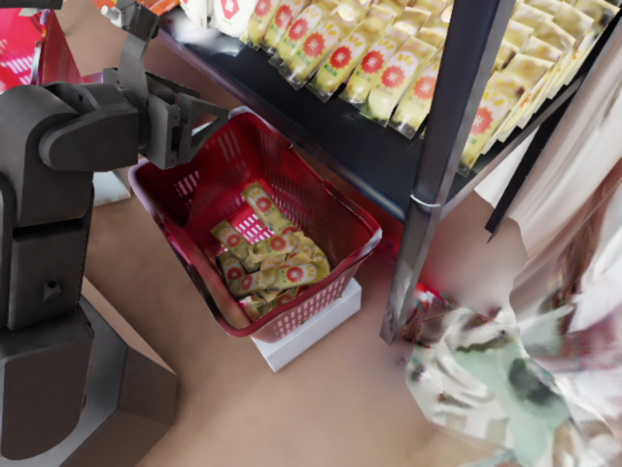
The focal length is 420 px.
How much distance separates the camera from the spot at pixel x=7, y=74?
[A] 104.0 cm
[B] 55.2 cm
[A]
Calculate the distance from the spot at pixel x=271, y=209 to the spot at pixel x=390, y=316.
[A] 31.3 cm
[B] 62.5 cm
[A]
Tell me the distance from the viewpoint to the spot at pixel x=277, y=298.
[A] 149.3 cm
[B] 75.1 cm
[B]
